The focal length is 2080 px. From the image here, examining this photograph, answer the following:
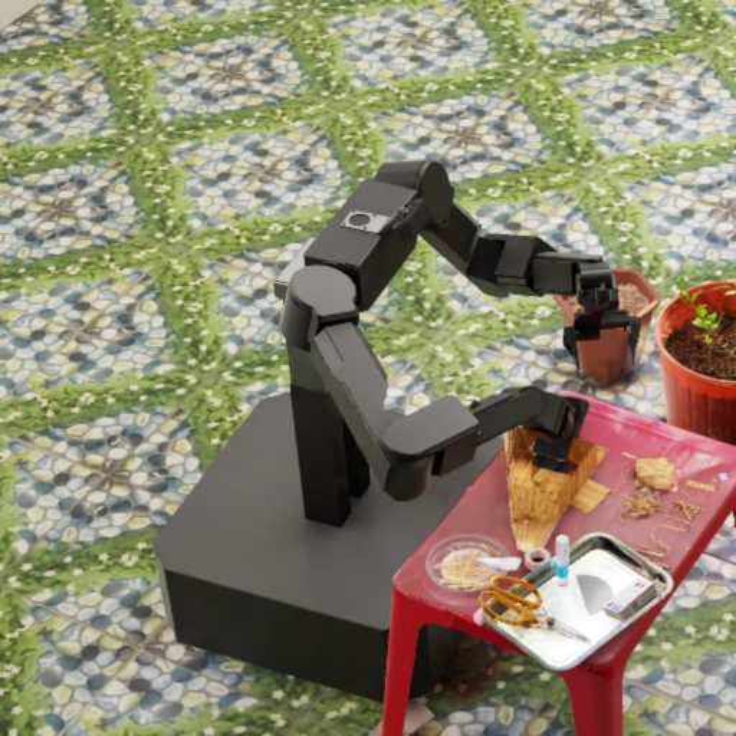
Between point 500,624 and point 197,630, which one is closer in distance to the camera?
point 500,624

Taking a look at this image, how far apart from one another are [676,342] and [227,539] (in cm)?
115.9

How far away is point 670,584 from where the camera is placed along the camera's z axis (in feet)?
11.881

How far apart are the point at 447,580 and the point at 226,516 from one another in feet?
2.327

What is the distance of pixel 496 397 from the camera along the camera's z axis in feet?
11.670

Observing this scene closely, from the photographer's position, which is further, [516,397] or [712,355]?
[712,355]

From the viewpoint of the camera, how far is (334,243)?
3733 mm

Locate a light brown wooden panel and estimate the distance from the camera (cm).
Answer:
[600,492], 385.1 cm

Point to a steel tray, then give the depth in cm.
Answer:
(569, 601), 363.4 cm

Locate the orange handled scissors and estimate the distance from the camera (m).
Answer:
(542, 617), 3.584 m

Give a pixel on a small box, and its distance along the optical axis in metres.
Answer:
(627, 598), 3.583 metres

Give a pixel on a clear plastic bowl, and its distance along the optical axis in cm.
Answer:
(443, 552), 374.8 cm

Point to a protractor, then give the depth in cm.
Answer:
(595, 588), 365.2 cm

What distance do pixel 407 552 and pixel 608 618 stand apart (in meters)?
0.636

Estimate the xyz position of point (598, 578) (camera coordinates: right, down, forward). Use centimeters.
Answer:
(40.7, 37.1, 367.1)

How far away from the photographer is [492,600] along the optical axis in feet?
11.880

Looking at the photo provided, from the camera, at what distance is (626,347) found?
4.809 metres

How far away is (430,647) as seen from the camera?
159.27 inches

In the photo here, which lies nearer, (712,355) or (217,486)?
(217,486)

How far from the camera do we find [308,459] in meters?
4.117

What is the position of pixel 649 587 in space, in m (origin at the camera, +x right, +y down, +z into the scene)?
(0.486, 0.379, 3.596)

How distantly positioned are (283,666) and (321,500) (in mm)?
339

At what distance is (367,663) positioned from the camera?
404.5 centimetres
